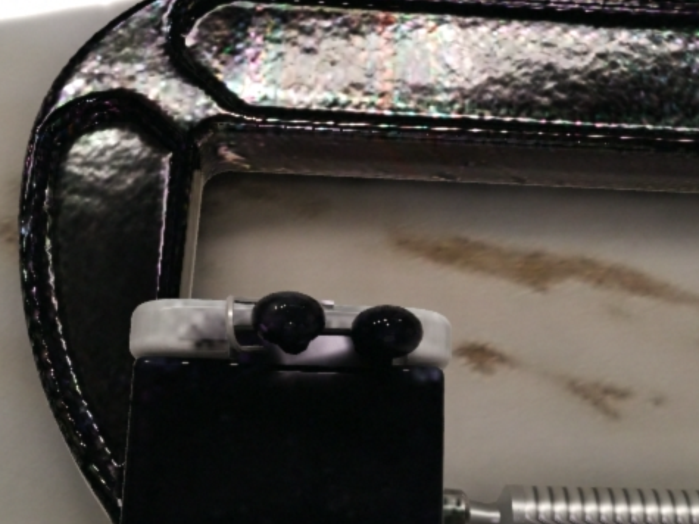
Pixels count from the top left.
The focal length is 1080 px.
(1) Can you tell how far the spot at pixel column 159, row 250 is from the camera, in m? Leave out the unit.
Solution: 0.224
(2) Pick the nearer of the spot at pixel column 567, row 93 and the spot at pixel column 358, row 429.
Solution: spot at pixel column 358, row 429
(3) Please compute the straight-line distance between the spot at pixel column 567, row 93 and the spot at pixel column 428, row 62. Report lengths in m. Leave out the unit.
Solution: 0.032
(4) Say the depth of the spot at pixel column 428, row 62. Report lengths in m. Leave out the unit.
Solution: 0.245
(5) Which is farther out, the spot at pixel column 437, row 393 or the spot at pixel column 214, row 158?
Solution: spot at pixel column 214, row 158
(6) How far back from the lens is the spot at pixel column 245, row 118, in m? Leave out the unit.
Solution: 0.232
(7) Quick check: how far is the spot at pixel column 159, row 250 from the spot at pixel column 214, row 158, in m? Leave out the unit.
Solution: 0.028
(8) What's the straight distance from the spot at pixel column 358, row 429 over to the spot at pixel column 245, row 118, in m? Leave out the unit.
Solution: 0.103
